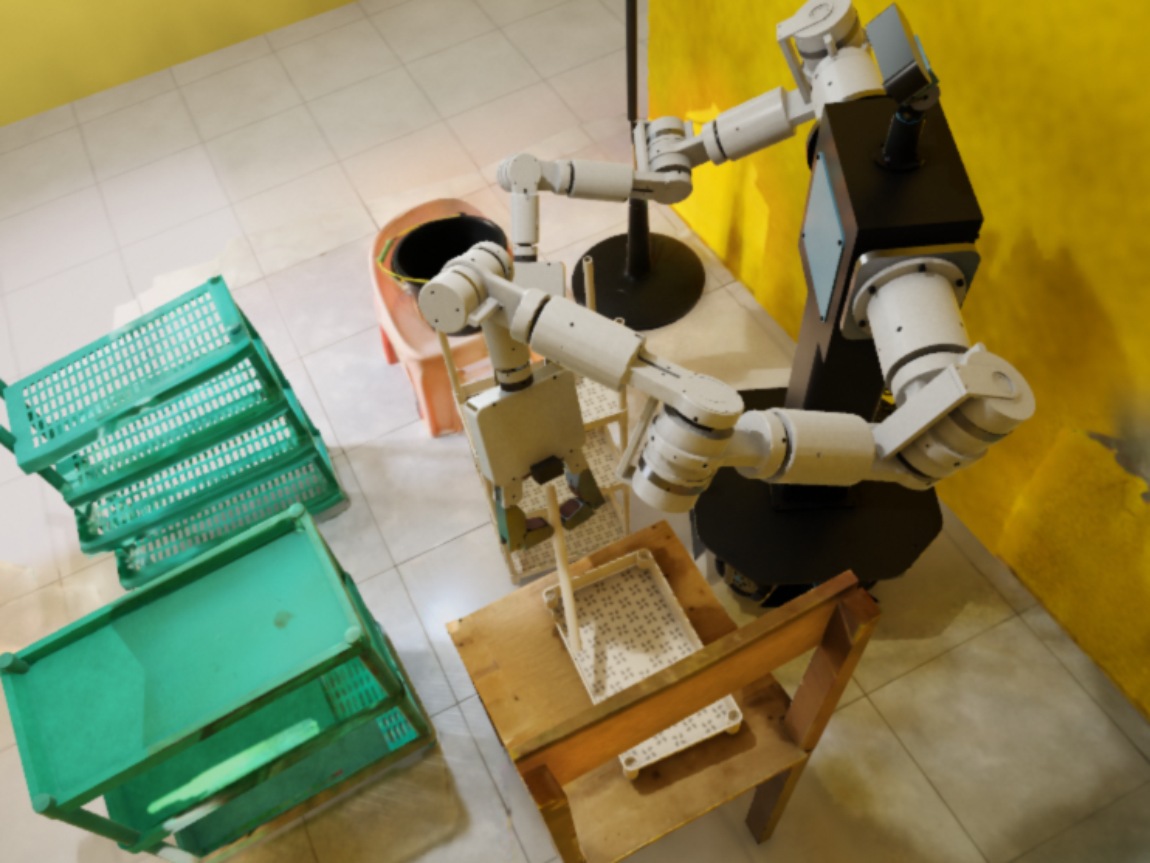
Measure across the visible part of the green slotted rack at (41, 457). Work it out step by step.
Real size ≈ 60.7 cm
Edge pixels: (51, 485), (291, 384)
Size in pixels = √((291 − 51)² + (485 − 384)²) = 260 px
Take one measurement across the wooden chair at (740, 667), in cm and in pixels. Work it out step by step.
Real size ≈ 42.1 cm
Edge pixels: (520, 776), (874, 601)
Size in pixels = √((874 − 520)² + (776 − 601)²) = 395 px
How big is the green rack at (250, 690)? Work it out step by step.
Real size ≈ 67.3 cm
Edge pixels: (31, 802), (380, 622)
Size in pixels = √((380 − 31)² + (802 − 622)²) = 393 px
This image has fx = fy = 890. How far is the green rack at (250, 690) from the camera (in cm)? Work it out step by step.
Depth = focal length × real size / size in pixels = 890 × 67.3 / 393 = 152.4 cm
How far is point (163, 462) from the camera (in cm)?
200.5
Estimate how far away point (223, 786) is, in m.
1.74
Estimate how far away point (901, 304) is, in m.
1.21
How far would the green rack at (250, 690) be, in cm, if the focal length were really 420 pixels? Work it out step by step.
Depth = focal length × real size / size in pixels = 420 × 67.3 / 393 = 71.9 cm
